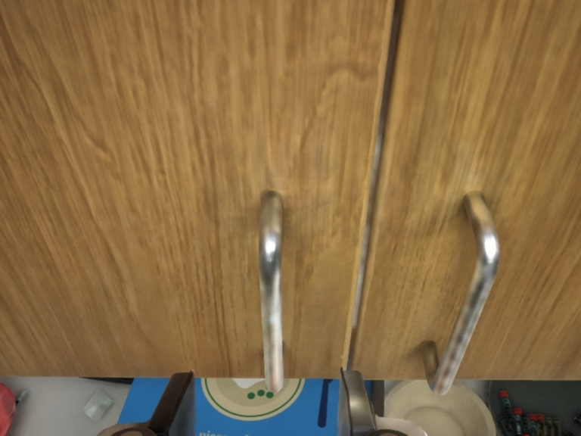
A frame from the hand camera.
nearest pick (the small translucent square at pixel (97, 402), point (169, 421)) - point (169, 421)
distance from camera to point (296, 147) - 0.20 meters
depth to point (26, 14) - 0.17 meters
dist point (286, 428) to the small translucent square at pixel (97, 402) - 0.35 meters
closest to lens, point (558, 319) or point (286, 428) - point (558, 319)
